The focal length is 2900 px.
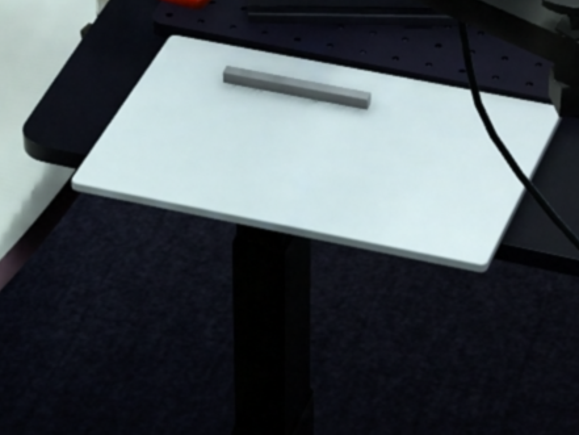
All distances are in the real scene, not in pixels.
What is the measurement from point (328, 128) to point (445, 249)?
0.16 meters

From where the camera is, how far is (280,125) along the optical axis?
208.3 cm

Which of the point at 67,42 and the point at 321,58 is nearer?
the point at 321,58

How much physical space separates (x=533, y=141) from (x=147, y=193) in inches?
10.99

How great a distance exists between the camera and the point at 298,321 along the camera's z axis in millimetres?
2508

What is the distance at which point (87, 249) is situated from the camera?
11.111 feet

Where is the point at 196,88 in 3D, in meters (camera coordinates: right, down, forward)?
(-0.068, -0.094, 2.118)

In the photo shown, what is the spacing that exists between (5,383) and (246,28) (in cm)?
112.5

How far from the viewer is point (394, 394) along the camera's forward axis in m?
3.19

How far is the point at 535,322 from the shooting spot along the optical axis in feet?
10.75

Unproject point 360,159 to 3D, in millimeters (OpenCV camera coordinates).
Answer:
(50, -41, 2052)

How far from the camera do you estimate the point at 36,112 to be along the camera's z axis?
6.924 ft

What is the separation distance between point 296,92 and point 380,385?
3.711ft

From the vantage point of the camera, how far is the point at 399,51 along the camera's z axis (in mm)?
2146

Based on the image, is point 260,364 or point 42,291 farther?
point 42,291

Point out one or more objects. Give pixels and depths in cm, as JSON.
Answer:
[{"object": "white rectangular panel", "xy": [448, 182], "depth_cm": 203.2}]

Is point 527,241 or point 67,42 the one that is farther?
point 67,42

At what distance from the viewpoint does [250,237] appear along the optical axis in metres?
2.42
